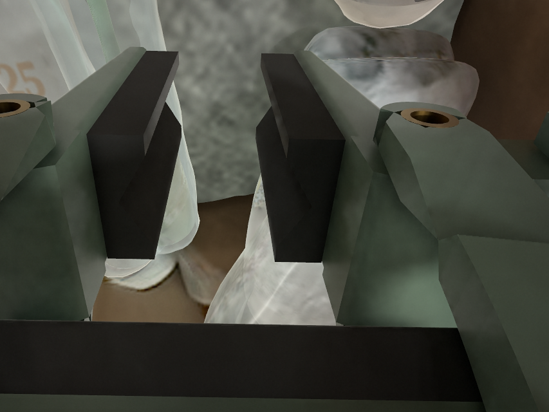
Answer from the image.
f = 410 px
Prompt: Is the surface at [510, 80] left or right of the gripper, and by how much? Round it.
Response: right: 14 cm

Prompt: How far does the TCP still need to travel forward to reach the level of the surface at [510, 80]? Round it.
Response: 11 cm

